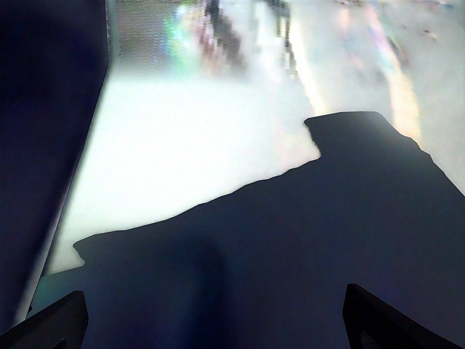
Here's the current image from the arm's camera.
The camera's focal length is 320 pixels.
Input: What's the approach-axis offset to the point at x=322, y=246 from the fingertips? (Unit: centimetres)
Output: 7.2 centimetres
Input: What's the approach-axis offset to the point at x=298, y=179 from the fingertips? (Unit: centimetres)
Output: 11.6 centimetres
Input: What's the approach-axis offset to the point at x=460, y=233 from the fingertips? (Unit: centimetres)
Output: 8.3 centimetres
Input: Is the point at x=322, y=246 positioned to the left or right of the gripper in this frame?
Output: Right
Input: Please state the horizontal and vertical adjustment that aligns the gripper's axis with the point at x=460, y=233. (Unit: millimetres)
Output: Right by 148 millimetres; down by 28 millimetres
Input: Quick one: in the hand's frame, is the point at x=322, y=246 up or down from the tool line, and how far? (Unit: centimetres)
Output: Down by 2.9 centimetres
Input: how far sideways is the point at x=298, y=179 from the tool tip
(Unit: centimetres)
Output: Right by 5.3 centimetres
